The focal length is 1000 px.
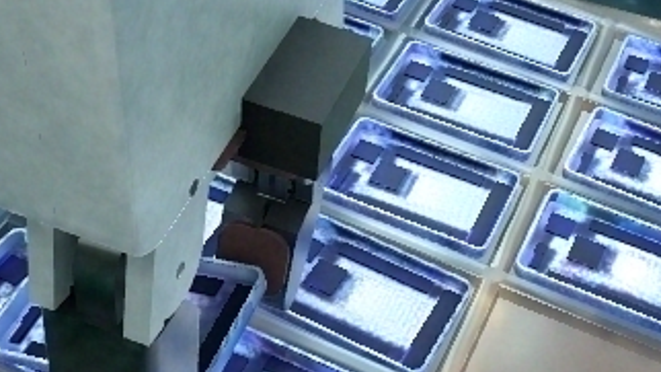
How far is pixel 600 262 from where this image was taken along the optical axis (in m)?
0.528

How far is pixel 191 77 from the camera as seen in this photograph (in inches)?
9.02

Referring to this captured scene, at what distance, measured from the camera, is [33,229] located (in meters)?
0.259

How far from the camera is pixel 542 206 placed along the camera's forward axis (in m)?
0.542

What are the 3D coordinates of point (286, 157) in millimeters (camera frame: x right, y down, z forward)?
(-12, -8, 277)

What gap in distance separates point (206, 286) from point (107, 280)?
15.2 centimetres

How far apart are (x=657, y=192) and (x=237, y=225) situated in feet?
0.907

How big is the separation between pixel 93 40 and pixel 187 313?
0.122m

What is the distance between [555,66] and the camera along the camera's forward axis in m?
0.635

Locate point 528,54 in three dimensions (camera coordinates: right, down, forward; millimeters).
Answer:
(129, -85, 644)

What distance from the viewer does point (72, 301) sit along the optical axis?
0.279m

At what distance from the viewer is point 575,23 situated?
665 millimetres

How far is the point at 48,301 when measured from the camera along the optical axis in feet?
0.892

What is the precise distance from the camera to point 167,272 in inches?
10.34

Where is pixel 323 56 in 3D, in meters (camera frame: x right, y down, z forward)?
(-0.002, -0.036, 0.282)
